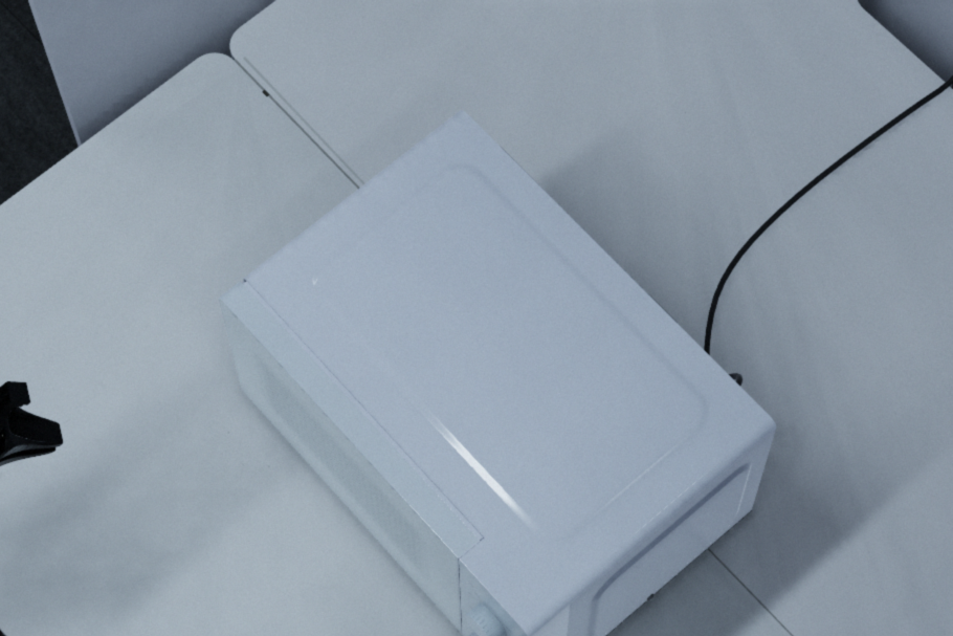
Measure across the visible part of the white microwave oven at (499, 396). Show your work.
True size ~ 48.8 cm
Endpoints: (333, 208), (666, 584)
Size in the image = sqrt((666 - 333)**2 + (584 - 208)**2) = 502 px
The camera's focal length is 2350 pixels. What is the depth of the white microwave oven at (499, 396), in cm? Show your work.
Distance = focal length * true size / size in the image = 2350 * 48.8 / 502 = 228.4 cm
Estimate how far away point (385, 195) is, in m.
2.289
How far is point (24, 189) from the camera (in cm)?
259.2
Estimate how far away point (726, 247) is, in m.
2.537
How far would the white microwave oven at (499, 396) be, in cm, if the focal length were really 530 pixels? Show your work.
Distance = focal length * true size / size in the image = 530 * 48.8 / 502 = 51.5 cm
